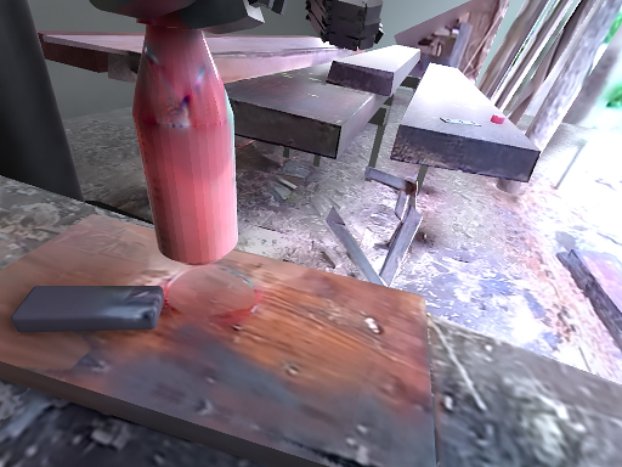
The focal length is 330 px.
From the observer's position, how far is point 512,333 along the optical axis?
133.2cm

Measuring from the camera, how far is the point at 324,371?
218mm

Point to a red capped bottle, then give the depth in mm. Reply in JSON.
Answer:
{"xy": [194, 130], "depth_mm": 180}

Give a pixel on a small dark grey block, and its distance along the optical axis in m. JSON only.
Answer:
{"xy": [34, 315], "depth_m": 0.206}

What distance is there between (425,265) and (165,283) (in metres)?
1.55

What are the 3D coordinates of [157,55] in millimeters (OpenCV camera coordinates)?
(-79, -91, 167)

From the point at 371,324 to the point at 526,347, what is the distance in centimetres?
135.2

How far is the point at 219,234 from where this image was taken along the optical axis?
22.3 cm

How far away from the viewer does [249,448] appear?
0.18m

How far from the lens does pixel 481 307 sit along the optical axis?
1442 millimetres

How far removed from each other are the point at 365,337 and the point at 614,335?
175.3cm

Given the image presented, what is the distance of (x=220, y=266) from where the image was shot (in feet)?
0.95

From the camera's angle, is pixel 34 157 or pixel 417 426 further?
pixel 34 157

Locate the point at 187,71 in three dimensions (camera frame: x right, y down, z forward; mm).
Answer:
(-65, -85, 171)

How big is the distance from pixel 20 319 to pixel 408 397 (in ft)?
0.82

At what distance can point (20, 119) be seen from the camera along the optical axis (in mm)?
492

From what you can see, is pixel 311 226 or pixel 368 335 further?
pixel 311 226

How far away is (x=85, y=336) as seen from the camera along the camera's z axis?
0.708ft

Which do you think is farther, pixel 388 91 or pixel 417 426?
pixel 388 91
